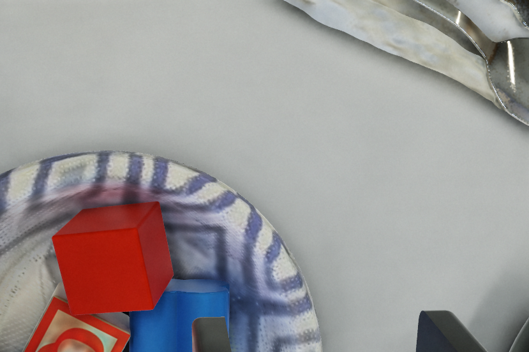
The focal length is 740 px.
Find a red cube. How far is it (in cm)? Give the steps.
Pixel: (110, 272)
Opposite edges: (58, 265), (169, 253)
Span in the image = √((169 - 58)² + (265 - 253)²) = 112 px
Actual span ≈ 4.0 cm
Depth = focal length · actual span / span in the image = 740 · 4.0 / 112 = 26.4 cm
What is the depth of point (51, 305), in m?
0.252
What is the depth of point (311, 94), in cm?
28.4
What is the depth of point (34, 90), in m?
0.274
